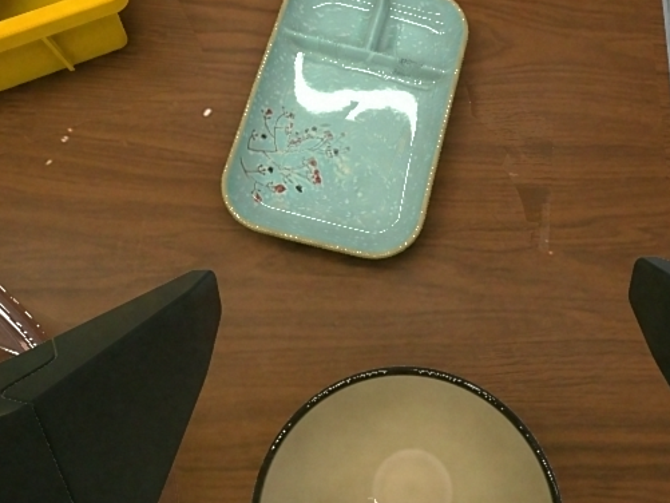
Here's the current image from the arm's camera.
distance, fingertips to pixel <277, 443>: 14.6 centimeters
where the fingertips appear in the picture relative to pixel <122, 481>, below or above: above
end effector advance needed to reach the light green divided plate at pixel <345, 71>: 32.0 centimeters
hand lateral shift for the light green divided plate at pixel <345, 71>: left: 3.4 centimeters
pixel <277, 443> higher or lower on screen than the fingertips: lower
